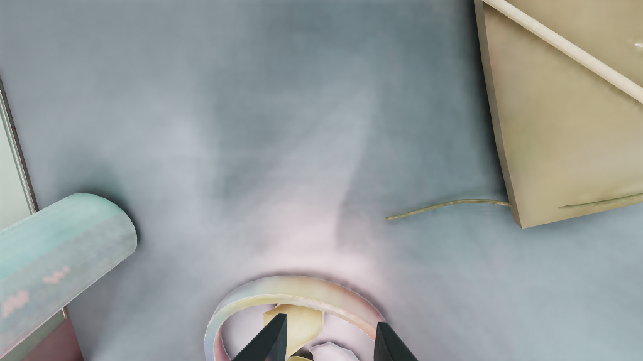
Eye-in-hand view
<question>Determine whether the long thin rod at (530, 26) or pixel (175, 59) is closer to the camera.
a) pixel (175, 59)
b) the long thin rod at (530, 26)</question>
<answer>b) the long thin rod at (530, 26)</answer>
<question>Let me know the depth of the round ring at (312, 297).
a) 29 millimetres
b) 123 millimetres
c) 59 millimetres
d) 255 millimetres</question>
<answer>b) 123 millimetres</answer>
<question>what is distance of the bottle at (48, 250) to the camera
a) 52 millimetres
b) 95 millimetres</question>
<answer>b) 95 millimetres</answer>
